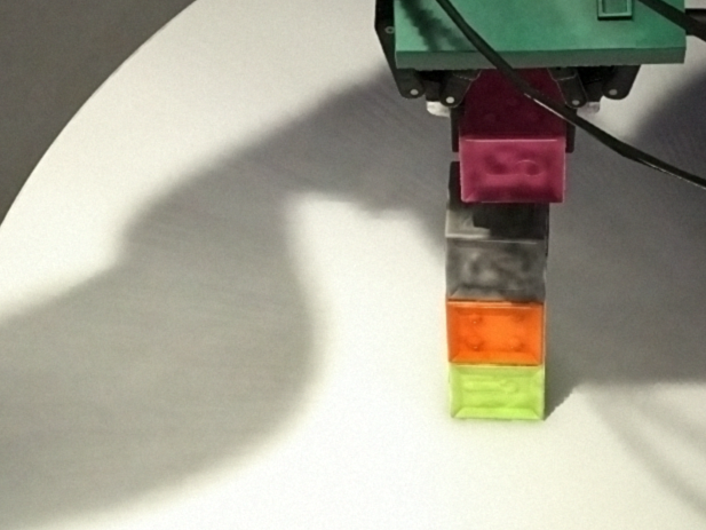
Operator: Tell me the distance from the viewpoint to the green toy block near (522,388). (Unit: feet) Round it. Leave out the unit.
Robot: 5
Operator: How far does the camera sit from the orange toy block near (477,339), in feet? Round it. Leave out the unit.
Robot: 5
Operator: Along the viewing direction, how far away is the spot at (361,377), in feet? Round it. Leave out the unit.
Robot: 6
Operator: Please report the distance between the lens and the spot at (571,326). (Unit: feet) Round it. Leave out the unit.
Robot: 6
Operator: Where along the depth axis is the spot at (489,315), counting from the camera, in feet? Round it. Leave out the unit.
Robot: 5
